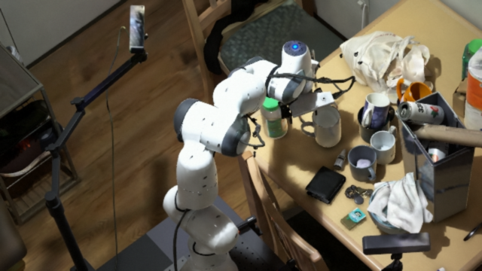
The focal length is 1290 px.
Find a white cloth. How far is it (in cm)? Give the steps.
Pixel: (404, 202)
Endpoints: (378, 215), (425, 196)
Size in the image = sqrt((425 - 378)**2 + (215 - 196)**2) = 51 px
Physical size ~ 15.2 cm
Depth = focal length * physical size / size in the image = 1290 * 15.2 / 51 = 384.5 cm
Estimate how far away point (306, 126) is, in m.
4.201
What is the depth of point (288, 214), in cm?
492.3
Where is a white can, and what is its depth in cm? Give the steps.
Pixel: (422, 110)
Endpoints: (419, 122), (422, 103)
Size in the image = sqrt((422 - 419)**2 + (122 - 103)**2) = 19 px
Physical size ~ 5.7 cm
Depth = focal length * physical size / size in the image = 1290 * 5.7 / 19 = 387.0 cm
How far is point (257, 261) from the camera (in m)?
3.963
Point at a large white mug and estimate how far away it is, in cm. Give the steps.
Pixel: (321, 128)
Endpoints: (315, 137), (339, 113)
Size in the image = sqrt((339 - 315)**2 + (137 - 113)**2) = 34 px
Physical size ~ 11.1 cm
Depth = focal length * physical size / size in the image = 1290 * 11.1 / 34 = 421.1 cm
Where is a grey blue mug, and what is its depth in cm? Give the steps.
Pixel: (367, 154)
Endpoints: (362, 145), (362, 181)
Size in the image = 181 - 145 = 36 px
Physical size ~ 11.5 cm
Depth = focal length * physical size / size in the image = 1290 * 11.5 / 36 = 412.1 cm
